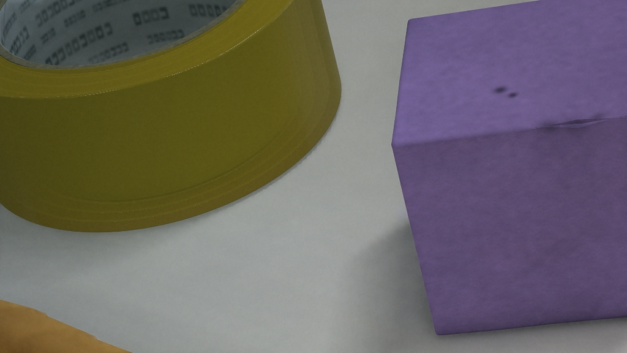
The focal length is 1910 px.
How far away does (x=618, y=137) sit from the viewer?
432 millimetres

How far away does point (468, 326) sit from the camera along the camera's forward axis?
0.468 meters

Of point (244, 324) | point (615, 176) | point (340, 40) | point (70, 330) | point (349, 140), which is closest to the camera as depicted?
point (70, 330)

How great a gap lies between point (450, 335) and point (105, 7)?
7.40 inches

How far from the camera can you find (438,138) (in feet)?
1.435

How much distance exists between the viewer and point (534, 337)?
463 millimetres

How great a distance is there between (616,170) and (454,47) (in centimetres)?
5.6

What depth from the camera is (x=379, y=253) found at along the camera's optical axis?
19.86 inches

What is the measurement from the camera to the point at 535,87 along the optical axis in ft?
1.462

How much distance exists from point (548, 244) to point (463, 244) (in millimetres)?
20

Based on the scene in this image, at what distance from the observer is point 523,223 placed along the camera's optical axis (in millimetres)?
448

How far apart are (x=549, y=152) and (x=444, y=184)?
26 millimetres

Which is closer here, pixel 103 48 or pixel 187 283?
pixel 187 283

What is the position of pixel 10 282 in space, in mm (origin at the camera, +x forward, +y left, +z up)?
(530, 84, -29)

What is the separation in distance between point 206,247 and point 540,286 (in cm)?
10.7

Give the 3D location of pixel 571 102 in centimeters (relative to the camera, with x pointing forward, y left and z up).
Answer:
(43.9, -5.9, 1.7)

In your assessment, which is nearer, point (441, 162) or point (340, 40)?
point (441, 162)

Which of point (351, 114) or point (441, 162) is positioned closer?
point (441, 162)

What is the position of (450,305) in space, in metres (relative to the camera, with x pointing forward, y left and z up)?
(0.465, -0.033, -0.031)

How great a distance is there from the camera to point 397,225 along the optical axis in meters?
0.513

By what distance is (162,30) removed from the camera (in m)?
0.608

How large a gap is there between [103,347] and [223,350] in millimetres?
109

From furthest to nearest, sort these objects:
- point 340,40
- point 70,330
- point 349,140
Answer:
point 340,40
point 349,140
point 70,330
